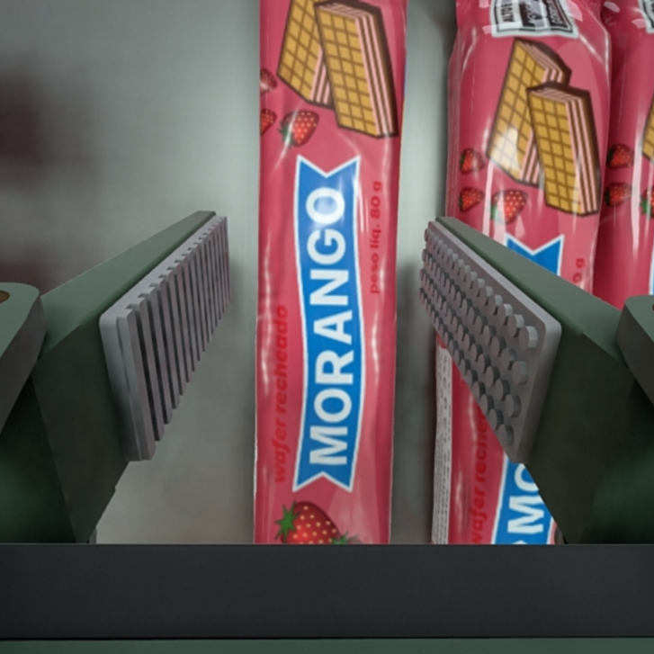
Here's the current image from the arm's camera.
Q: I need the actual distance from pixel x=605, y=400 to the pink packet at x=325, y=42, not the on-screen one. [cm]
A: 11.5
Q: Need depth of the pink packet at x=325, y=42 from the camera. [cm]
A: 12.2
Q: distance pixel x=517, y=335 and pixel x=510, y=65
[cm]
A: 9.6
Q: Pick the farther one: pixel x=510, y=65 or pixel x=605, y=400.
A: pixel x=510, y=65
